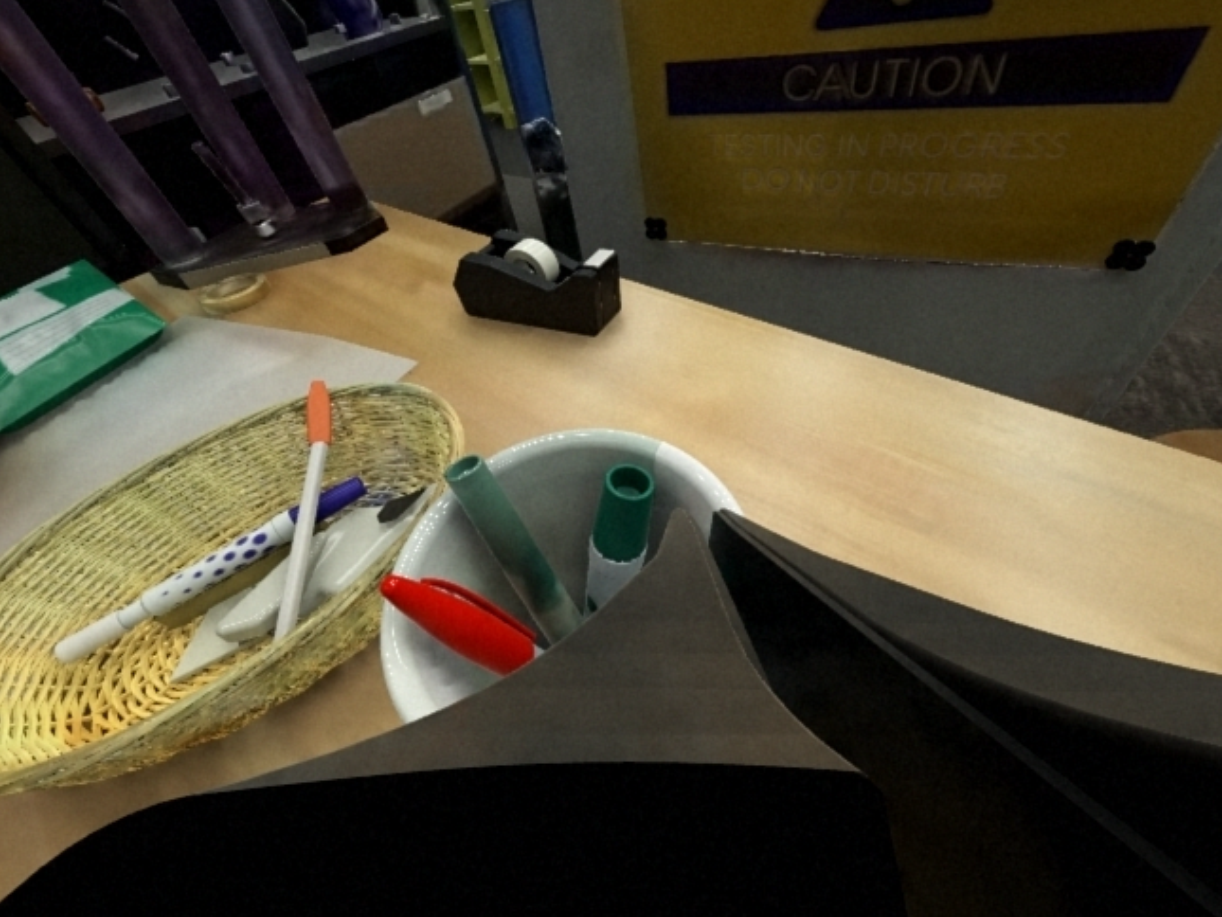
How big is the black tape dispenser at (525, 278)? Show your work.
Actual size ≈ 13.9 cm
Edges: (457, 267), (621, 295)
Apparent size = sqrt((621 - 457)^2 + (295 - 267)^2) = 166 px
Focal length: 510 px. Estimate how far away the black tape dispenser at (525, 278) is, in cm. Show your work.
Depth = focal length * actual size / apparent size = 510 * 13.9 / 166 = 42.7 cm
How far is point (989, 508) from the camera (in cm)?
26.8
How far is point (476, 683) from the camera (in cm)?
14.1
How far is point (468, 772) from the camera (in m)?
0.025
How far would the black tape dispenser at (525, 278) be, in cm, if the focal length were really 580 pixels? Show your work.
Depth = focal length * actual size / apparent size = 580 * 13.9 / 166 = 48.6 cm
